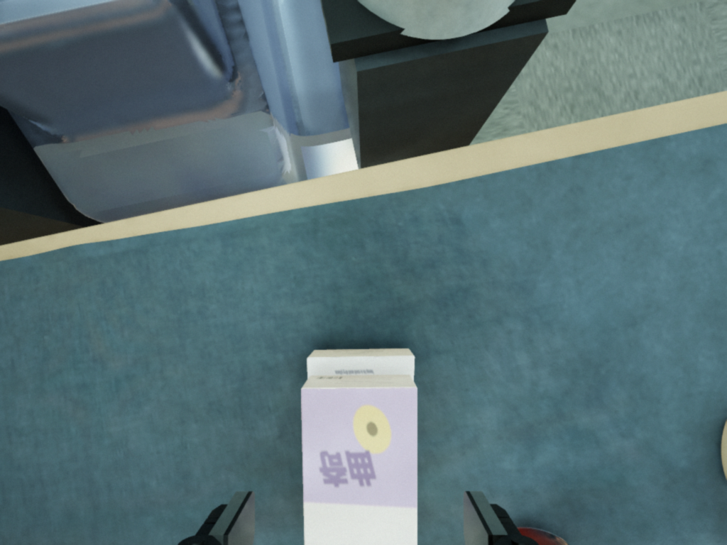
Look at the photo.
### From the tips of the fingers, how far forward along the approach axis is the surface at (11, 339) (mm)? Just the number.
124

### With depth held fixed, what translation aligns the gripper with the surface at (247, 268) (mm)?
left: 79 and up: 107

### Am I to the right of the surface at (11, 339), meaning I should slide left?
yes

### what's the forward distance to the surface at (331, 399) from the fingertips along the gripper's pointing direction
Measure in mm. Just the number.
46

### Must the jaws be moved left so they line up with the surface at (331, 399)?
yes

